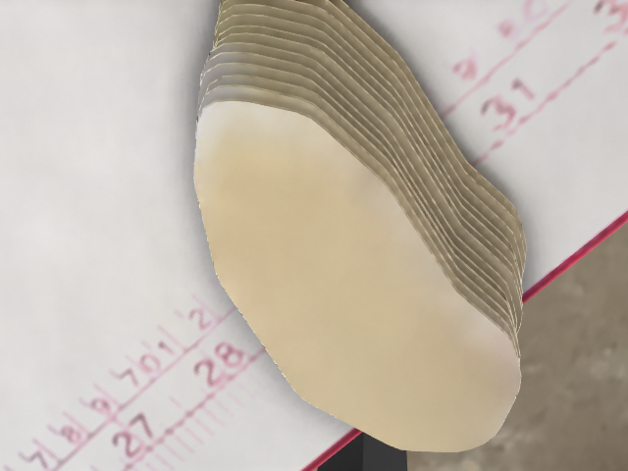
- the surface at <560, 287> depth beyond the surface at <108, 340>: 83 cm
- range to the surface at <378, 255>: 14 cm
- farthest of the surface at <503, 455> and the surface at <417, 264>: the surface at <503, 455>
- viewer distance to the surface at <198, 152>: 14 cm
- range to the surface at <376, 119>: 14 cm
